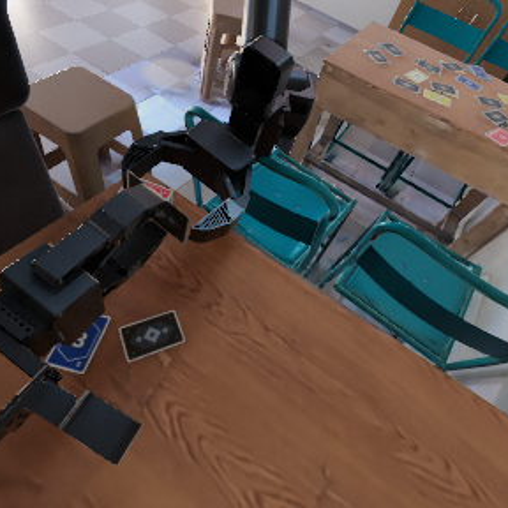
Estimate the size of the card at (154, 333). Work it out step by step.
Real size ~ 8.3 cm
Opposite edges: (121, 345), (179, 326)
Size in the image = sqrt((179 - 121)**2 + (345 - 326)**2) = 61 px
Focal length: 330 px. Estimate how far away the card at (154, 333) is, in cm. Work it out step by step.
Depth = focal length * real size / size in the image = 330 * 8.3 / 61 = 44.9 cm
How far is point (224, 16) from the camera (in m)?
1.644
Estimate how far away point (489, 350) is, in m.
0.655
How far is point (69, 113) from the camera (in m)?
1.030
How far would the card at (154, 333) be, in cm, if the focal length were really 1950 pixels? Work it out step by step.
Depth = focal length * real size / size in the image = 1950 * 8.3 / 61 = 265.3 cm
